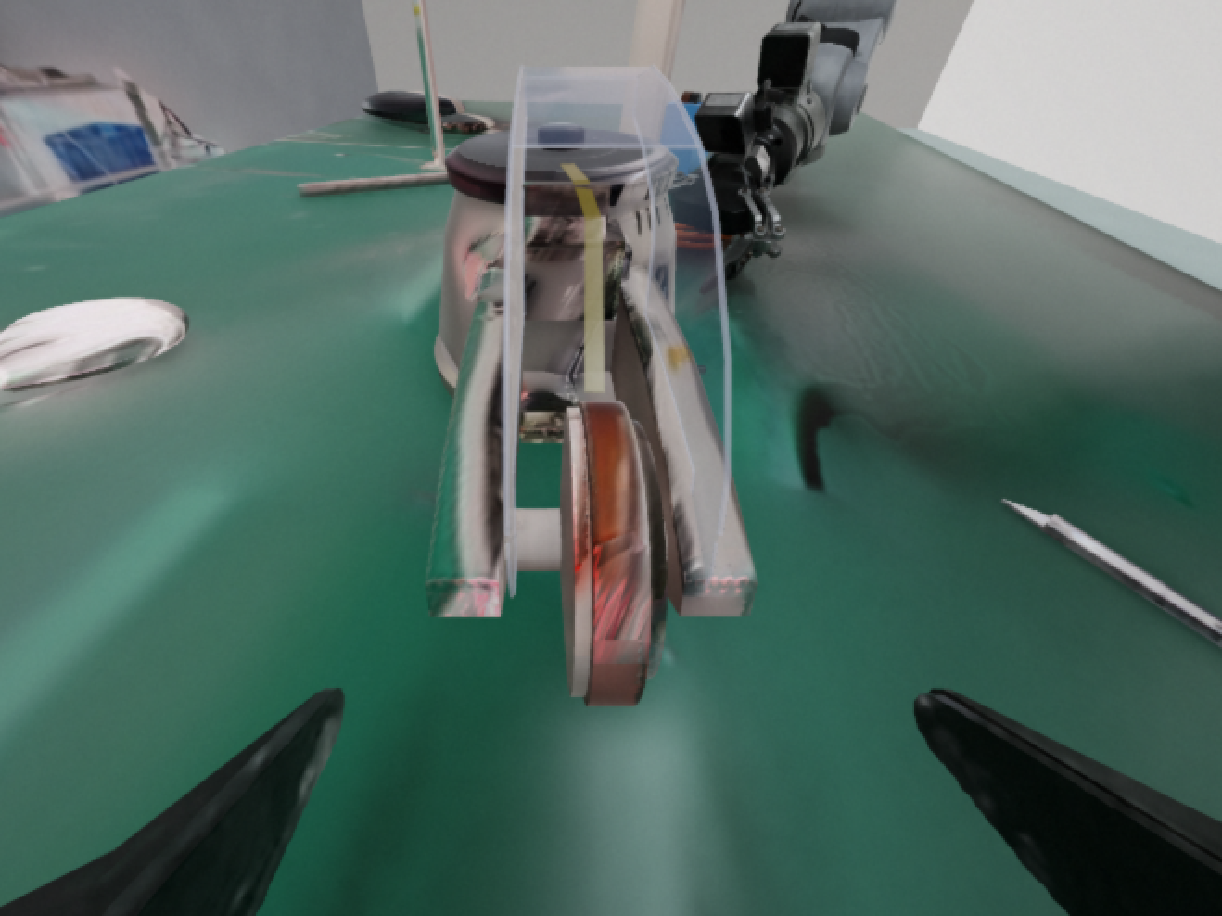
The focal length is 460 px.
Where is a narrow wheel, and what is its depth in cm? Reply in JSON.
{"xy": [618, 594], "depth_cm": 9.7}
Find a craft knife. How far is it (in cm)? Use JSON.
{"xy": [1122, 568], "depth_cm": 20.1}
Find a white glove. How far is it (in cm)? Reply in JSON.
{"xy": [62, 342], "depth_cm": 31.2}
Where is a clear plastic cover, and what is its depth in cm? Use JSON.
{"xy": [707, 379], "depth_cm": 11.2}
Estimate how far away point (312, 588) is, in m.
0.198
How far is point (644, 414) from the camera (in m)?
0.160
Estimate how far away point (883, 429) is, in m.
0.277
